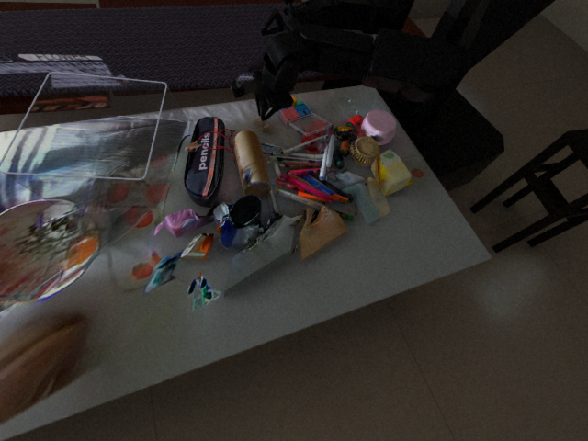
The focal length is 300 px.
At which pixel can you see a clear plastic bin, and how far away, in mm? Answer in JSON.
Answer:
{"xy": [113, 134], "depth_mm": 745}

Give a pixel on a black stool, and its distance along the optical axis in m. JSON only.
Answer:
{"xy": [551, 203], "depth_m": 1.016}

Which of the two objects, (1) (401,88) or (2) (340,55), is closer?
(2) (340,55)

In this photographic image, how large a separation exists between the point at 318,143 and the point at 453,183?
72.0 centimetres

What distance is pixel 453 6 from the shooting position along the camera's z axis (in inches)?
35.59

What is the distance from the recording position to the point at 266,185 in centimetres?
67.7

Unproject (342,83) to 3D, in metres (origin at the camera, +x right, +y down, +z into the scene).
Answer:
(0.201, -0.573, 1.245)

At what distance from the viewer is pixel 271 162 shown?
2.539 feet

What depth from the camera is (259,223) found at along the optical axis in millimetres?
639

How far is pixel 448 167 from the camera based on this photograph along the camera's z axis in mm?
1096

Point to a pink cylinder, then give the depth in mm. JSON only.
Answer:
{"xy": [378, 130], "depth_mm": 817}

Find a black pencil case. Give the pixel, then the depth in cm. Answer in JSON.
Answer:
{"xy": [197, 171], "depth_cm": 66.5}

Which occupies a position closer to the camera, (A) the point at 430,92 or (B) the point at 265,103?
(A) the point at 430,92

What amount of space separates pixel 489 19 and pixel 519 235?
2.832 feet

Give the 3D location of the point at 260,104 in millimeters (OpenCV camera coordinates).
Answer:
(-79, -273, 702)

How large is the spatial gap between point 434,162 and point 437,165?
0.063 feet

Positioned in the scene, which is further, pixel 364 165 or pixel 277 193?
pixel 364 165

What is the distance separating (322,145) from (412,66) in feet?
0.97

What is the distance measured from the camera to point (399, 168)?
0.75 meters

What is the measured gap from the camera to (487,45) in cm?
57.8

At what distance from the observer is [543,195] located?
103.7cm
